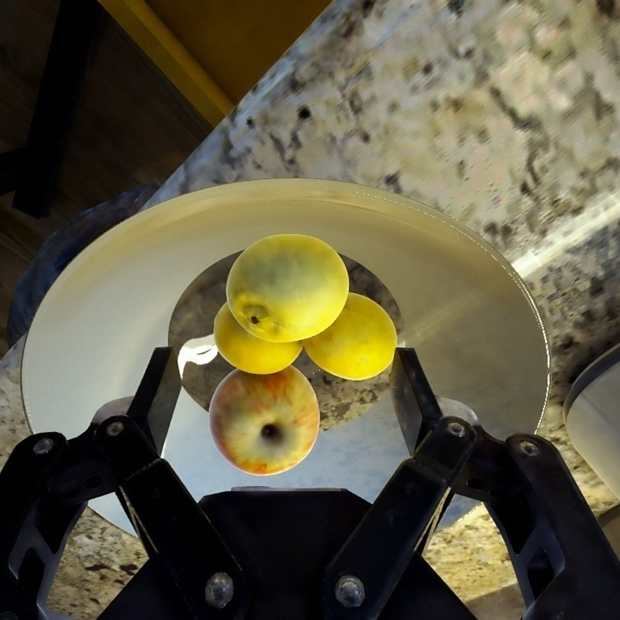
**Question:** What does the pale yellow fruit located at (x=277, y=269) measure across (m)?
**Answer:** 0.066

